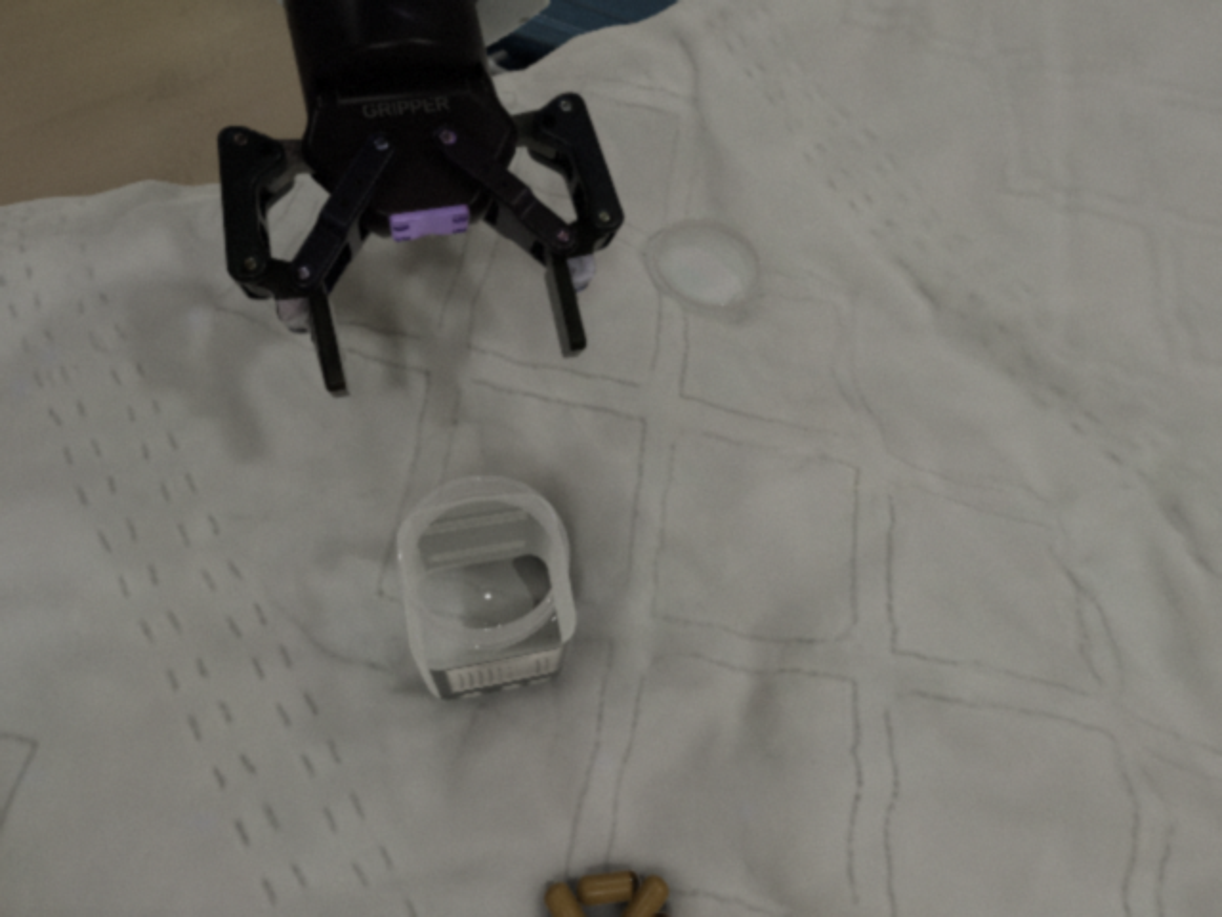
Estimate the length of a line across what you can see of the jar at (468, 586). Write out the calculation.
True span ≈ 6.0 cm
Edge pixels: (403, 598), (568, 569)
Apparent span = √((568 - 403)² + (598 - 569)²) = 168 px
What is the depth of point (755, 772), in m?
0.360
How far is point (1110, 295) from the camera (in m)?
0.515
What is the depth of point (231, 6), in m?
1.542
